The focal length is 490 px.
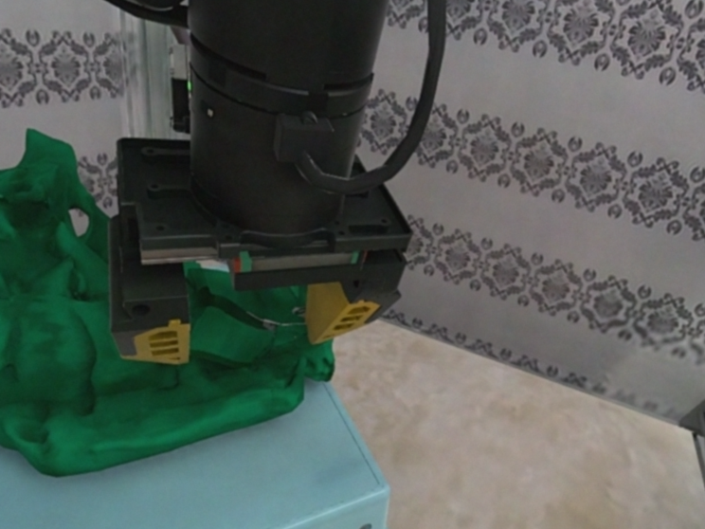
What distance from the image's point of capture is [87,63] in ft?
1.914

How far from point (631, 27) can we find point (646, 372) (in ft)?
1.204

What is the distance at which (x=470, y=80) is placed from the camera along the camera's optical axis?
49.7 cm

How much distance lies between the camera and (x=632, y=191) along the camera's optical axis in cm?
46.6

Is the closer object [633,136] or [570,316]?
[633,136]

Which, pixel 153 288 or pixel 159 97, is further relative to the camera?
pixel 159 97

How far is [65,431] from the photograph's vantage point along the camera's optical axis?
25.7 centimetres

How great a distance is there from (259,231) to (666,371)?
1.750ft

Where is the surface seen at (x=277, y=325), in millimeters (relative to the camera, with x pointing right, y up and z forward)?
(-38, -33, 274)

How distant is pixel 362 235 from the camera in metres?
0.195

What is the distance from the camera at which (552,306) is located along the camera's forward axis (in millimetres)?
548

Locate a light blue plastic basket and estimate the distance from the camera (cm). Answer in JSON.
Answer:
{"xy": [314, 458], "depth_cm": 28.6}

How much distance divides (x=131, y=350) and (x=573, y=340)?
49.3 cm

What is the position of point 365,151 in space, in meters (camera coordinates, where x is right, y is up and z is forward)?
(0.019, 0.132, 0.579)

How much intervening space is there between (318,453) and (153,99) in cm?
51.4

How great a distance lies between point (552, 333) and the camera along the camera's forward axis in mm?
560

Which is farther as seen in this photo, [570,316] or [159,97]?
[159,97]

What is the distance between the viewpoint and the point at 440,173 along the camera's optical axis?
21.63 inches
